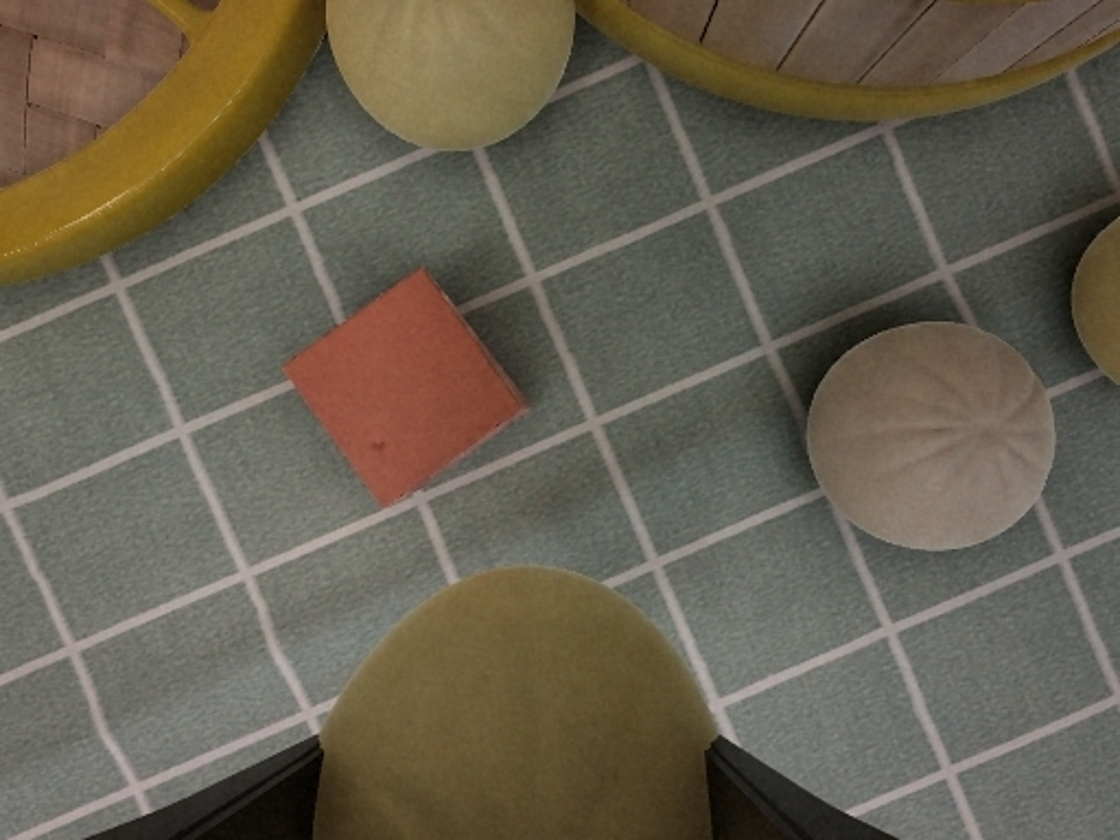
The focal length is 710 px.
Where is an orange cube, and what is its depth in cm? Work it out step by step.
Position in the image: (366, 388)
Endpoints: (354, 314), (459, 460)
Size in pixels = √((459 - 354)² + (460 - 314)²) = 180 px
Actual size ≈ 3.6 cm
Distance = focal length · actual size / size in pixels = 710 · 3.6 / 180 = 14.2 cm
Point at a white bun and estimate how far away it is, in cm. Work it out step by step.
Position in the image: (932, 394)
Endpoints: (930, 322), (930, 550)
Size in pixels = 550 - 322 = 228 px
Actual size ≈ 4.9 cm
Distance = focal length · actual size / size in pixels = 710 · 4.9 / 228 = 15.3 cm
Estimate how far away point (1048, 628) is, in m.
0.178
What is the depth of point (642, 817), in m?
0.074
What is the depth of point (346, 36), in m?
0.143
